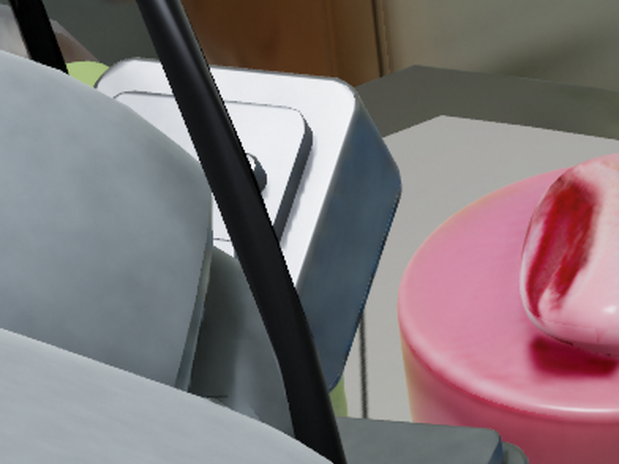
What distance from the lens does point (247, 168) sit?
72.9 centimetres

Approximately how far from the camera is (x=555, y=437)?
1113 mm

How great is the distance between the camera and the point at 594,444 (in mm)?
1111

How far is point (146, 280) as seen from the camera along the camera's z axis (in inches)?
29.88

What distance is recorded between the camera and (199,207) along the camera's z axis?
775 millimetres

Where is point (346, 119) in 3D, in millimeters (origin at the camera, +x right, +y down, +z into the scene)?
(5, -16, 865)

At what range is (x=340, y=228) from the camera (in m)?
0.86

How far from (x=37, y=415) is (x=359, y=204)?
20.9 cm

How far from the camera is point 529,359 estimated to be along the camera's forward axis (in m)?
1.12

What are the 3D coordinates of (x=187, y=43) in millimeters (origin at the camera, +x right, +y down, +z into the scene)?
(-15, -22, 733)

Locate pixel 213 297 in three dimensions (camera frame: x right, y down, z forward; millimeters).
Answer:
(-12, 8, 778)

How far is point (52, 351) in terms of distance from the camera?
2.281 ft

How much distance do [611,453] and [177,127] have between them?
0.26 m

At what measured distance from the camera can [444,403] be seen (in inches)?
44.38
